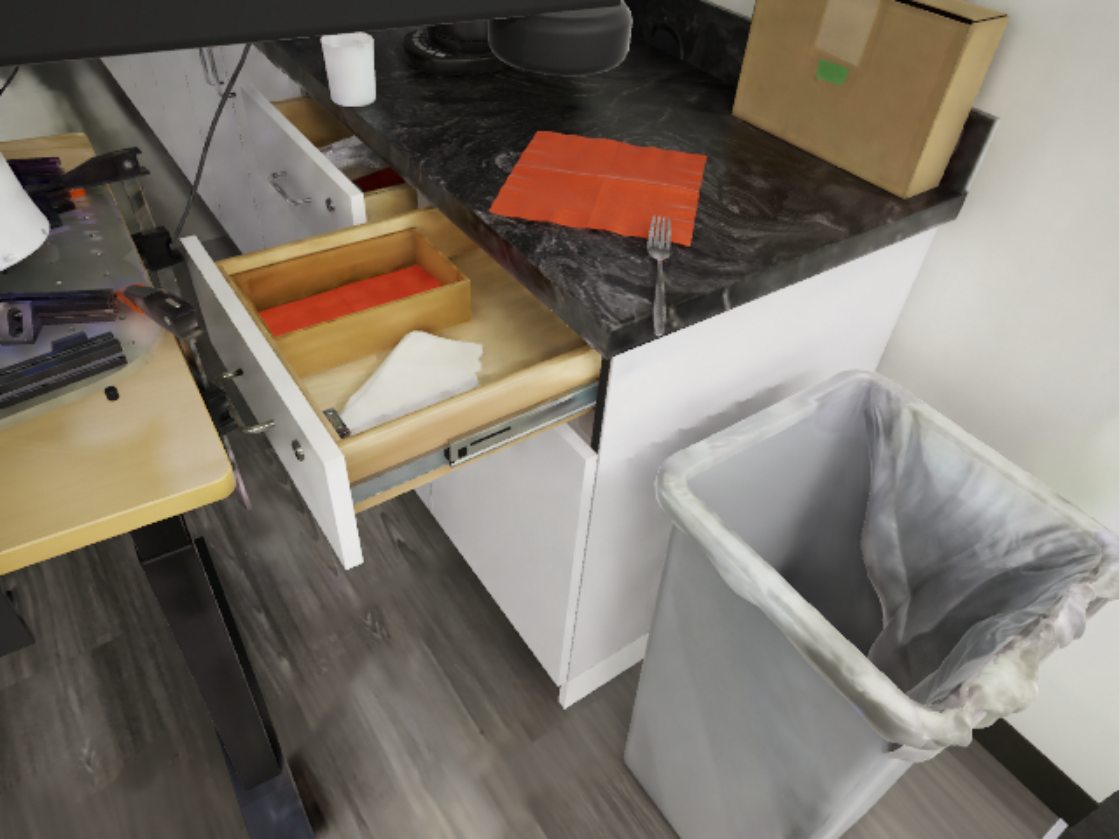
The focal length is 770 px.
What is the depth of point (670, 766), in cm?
115.9
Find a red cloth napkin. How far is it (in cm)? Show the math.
Position in the image: (563, 163)
Edge pixels: (512, 170), (697, 200)
Span in the image = sqrt((697 - 512)**2 + (200 - 170)**2) = 187 px
Real span ~ 24.2 cm
Distance from the camera = focal length * real span / span in the image = 770 * 24.2 / 187 = 99.6 cm
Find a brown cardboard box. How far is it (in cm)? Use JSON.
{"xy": [917, 58], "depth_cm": 94.3}
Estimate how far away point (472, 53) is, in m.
1.246
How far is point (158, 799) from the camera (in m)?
1.231
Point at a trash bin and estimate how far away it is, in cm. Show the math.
Position in the image: (794, 668)
Edge pixels: (722, 431), (940, 749)
Span in the image = sqrt((940 - 722)**2 + (749 - 431)**2) = 386 px
Real span ~ 38.5 cm
Distance from the camera = focal length * real span / span in the image = 770 * 38.5 / 386 = 76.8 cm
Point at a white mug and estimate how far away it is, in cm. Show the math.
Position in the image: (340, 60)
Edge pixels: (327, 71), (374, 69)
Span in the image = sqrt((374 - 327)**2 + (71 - 69)**2) = 47 px
Real span ~ 6.5 cm
Distance from the camera = focal length * real span / span in the image = 770 * 6.5 / 47 = 106.5 cm
